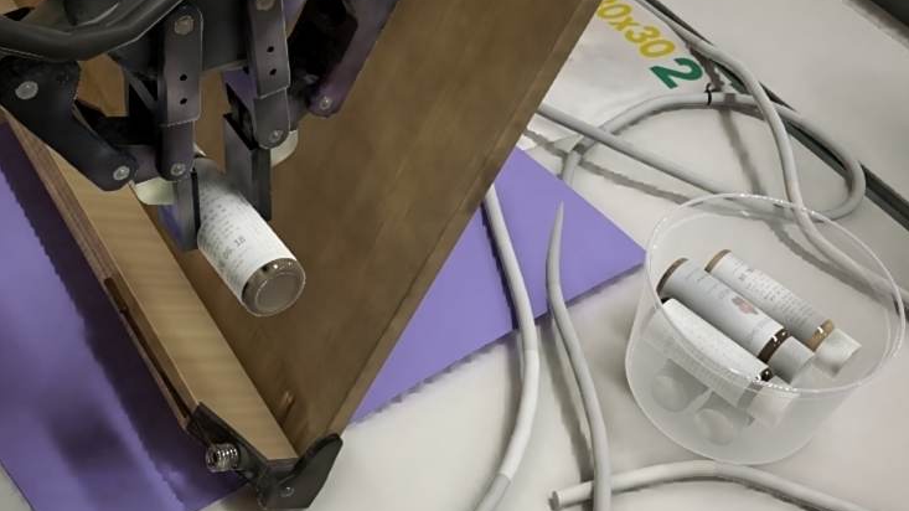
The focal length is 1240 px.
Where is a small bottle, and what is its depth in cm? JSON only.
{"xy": [262, 261], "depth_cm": 40.7}
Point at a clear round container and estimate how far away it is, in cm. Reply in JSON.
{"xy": [664, 359], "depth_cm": 54.9}
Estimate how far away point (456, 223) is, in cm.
44.2
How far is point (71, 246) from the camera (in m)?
0.601
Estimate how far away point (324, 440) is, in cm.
49.6
